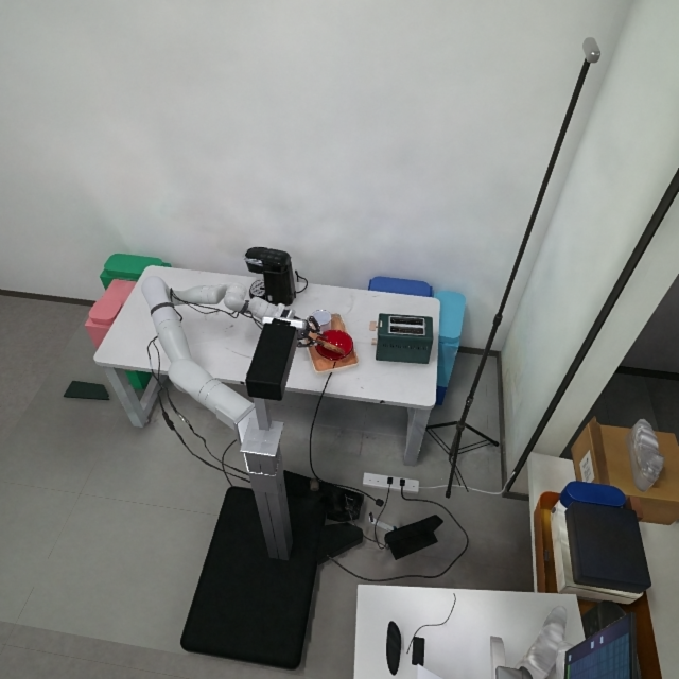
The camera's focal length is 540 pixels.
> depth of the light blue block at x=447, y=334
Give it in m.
2.36 m.
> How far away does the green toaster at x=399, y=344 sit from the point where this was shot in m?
2.12 m.
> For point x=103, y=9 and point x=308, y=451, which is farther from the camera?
Point x=308, y=451.
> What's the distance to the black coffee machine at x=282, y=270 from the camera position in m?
2.27 m.
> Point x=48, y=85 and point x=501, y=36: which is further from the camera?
Point x=48, y=85.
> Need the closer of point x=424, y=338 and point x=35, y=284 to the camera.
Point x=424, y=338.
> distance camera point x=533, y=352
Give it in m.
2.25 m.
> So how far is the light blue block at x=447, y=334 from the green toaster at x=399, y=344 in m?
0.33 m.
